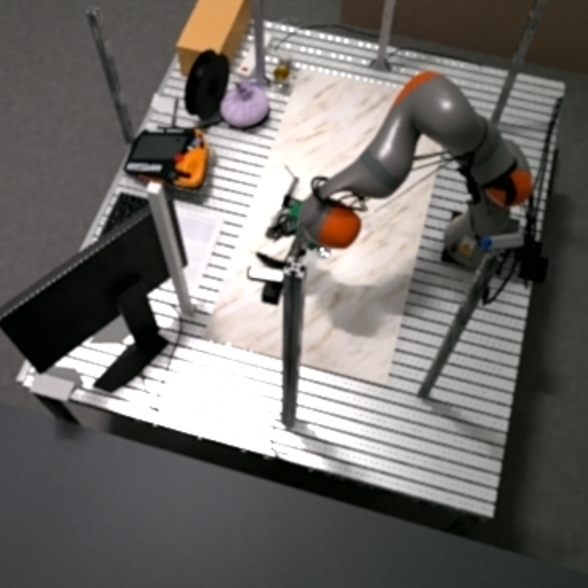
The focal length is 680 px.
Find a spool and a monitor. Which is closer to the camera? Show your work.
Spool: pixel (201, 76), depth ≈ 234.1 cm
Monitor: pixel (49, 302), depth ≈ 170.2 cm
Compare the depths: 170.2 < 234.1
Answer: monitor
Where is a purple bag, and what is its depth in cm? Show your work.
Pixel: (241, 102)
Edge pixels: (221, 115), (265, 93)
Size in the image = sqrt((265 - 221)^2 + (115 - 93)^2) = 49 px
True size ≈ 18.1 cm
Depth = focal length * true size / size in the image = 680 * 18.1 / 49 = 251.2 cm
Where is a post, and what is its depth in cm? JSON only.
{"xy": [159, 204], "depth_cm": 168.1}
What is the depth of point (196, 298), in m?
2.258
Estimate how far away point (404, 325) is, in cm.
220.5
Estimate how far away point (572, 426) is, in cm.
284.0
